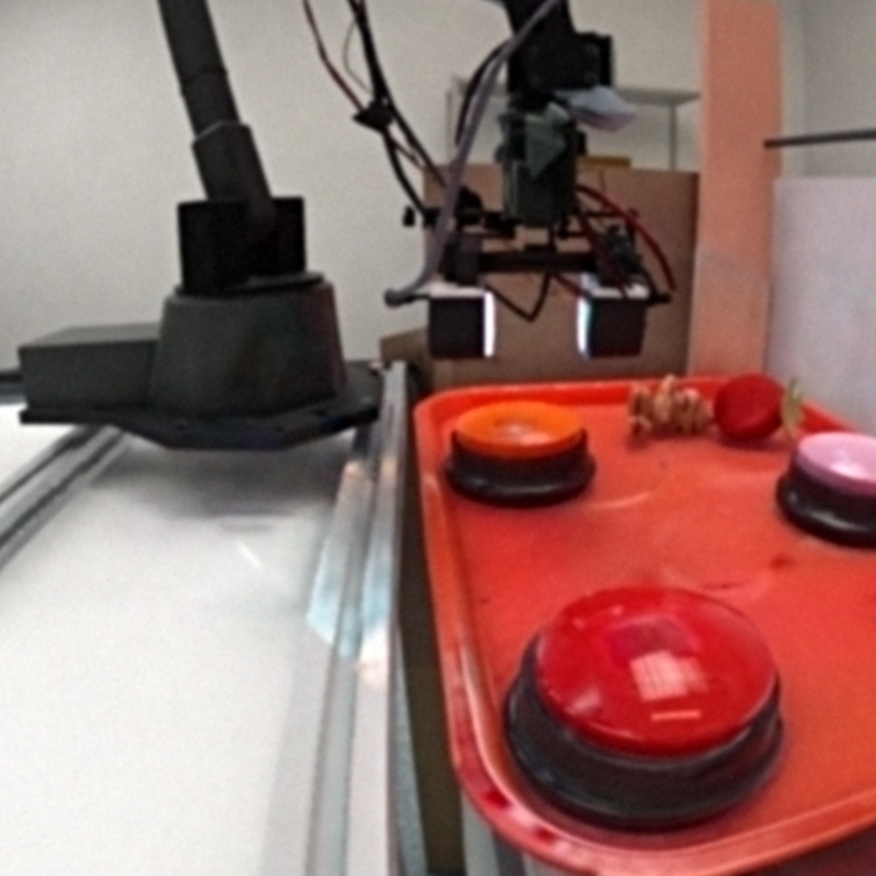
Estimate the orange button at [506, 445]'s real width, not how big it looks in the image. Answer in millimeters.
80
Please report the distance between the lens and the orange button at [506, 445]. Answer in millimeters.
330
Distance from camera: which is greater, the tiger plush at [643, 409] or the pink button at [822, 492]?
tiger plush
